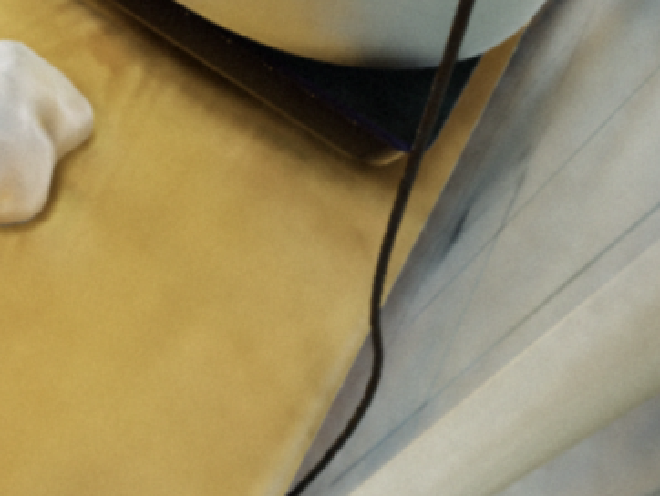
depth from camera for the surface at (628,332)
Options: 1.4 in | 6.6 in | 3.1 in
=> 6.6 in
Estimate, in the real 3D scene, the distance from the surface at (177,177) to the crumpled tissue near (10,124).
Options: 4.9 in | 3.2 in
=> 3.2 in
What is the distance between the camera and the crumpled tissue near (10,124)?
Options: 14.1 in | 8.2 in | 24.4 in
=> 14.1 in
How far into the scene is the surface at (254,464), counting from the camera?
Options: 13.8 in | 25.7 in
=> 13.8 in
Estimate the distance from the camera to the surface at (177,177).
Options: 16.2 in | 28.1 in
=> 16.2 in
